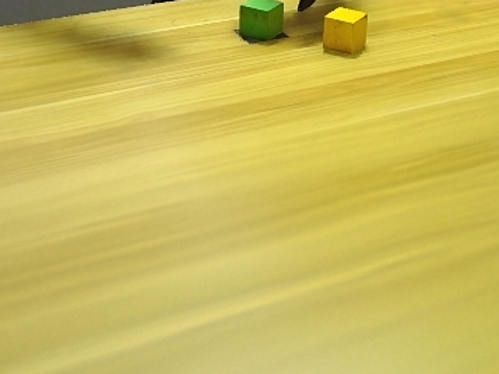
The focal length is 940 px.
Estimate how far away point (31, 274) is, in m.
0.708
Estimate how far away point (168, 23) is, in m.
1.176
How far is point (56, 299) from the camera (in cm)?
68.2
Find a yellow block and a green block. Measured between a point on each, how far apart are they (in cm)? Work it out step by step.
Yellow block: pixel (350, 38), depth ≈ 108.7 cm
Green block: pixel (267, 14), depth ≈ 111.0 cm
Gap across the image ≈ 9.9 cm
Depth gap = 111.0 − 108.7 = 2.3 cm
Distance = √(gap across the image² + depth gap²) = √(9.9² + 2.3²) = 10.2 cm
